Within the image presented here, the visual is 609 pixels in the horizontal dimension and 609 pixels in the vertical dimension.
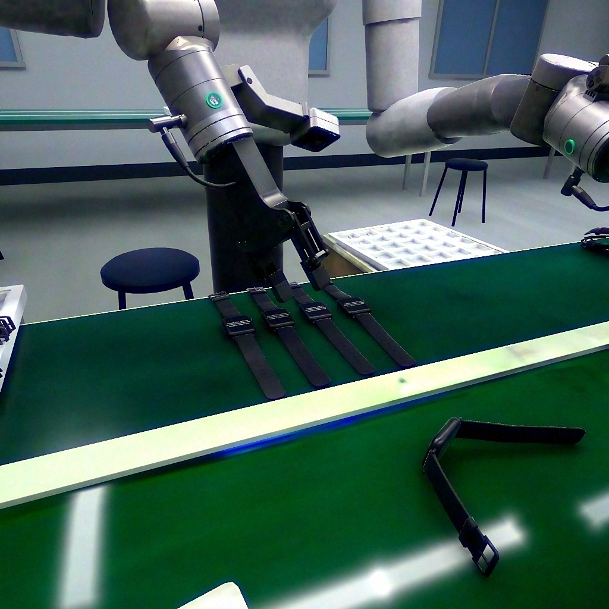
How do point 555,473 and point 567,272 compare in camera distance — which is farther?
point 567,272

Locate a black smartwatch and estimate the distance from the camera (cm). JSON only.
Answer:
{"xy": [451, 505], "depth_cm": 31.2}

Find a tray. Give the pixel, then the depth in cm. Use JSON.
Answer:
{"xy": [329, 243], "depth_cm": 120.5}

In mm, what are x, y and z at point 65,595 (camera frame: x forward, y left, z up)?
(270, 147, -179)

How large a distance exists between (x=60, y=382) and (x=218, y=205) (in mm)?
358

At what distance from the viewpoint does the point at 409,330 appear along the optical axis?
1.820 feet

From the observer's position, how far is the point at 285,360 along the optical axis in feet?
1.616

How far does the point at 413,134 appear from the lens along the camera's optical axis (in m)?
0.644

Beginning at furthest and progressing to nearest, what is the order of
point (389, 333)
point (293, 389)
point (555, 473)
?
1. point (389, 333)
2. point (293, 389)
3. point (555, 473)

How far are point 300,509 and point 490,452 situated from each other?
17.4cm

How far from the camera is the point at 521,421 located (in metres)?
0.415

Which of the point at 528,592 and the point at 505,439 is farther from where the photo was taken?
the point at 505,439

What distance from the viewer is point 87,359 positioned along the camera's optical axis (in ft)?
1.592

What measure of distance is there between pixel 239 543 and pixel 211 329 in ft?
0.950

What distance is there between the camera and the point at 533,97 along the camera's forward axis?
1.490ft

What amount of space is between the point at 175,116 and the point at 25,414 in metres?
0.303

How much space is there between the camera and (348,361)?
0.489m

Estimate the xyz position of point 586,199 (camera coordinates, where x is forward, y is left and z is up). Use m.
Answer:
(0.424, -0.272, 0.101)

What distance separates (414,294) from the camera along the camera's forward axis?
2.129 feet
